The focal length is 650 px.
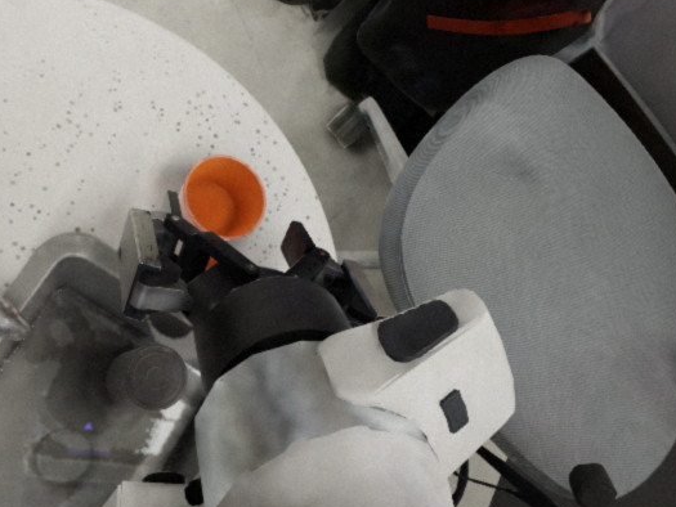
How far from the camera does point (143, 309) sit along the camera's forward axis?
303mm

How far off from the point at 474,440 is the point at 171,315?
0.779 ft

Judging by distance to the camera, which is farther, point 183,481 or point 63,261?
point 63,261

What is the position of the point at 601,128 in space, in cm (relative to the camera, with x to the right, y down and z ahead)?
(34.4, -16.5, 88.7)

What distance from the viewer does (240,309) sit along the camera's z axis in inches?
11.07

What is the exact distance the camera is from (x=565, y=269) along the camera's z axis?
79.7 cm

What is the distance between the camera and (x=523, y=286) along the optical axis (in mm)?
759

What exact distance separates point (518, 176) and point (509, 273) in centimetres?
11.9

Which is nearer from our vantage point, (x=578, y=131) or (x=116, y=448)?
(x=116, y=448)

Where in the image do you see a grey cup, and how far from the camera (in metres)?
[129, 382], 0.415 metres

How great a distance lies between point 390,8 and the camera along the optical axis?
110.0cm

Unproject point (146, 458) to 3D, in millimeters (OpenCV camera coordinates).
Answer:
(-140, 150, 469)

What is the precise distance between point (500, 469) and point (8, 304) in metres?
0.276

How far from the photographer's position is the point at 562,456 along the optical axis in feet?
2.470

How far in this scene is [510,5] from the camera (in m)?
0.953

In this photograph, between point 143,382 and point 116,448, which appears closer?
point 143,382

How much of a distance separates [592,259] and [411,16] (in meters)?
0.496

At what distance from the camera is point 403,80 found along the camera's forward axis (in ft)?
4.051
